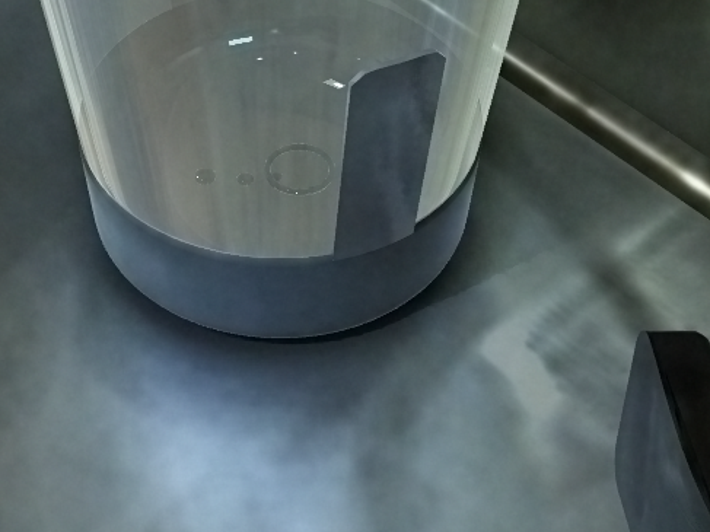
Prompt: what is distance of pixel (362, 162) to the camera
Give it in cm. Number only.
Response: 18.5

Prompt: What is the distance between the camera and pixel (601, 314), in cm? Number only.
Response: 22.8

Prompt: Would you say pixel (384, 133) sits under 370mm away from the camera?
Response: Yes

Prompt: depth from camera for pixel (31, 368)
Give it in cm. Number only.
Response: 21.6

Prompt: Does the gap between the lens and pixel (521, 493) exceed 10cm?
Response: Yes

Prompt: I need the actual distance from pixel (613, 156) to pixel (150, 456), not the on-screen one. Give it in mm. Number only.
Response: 113

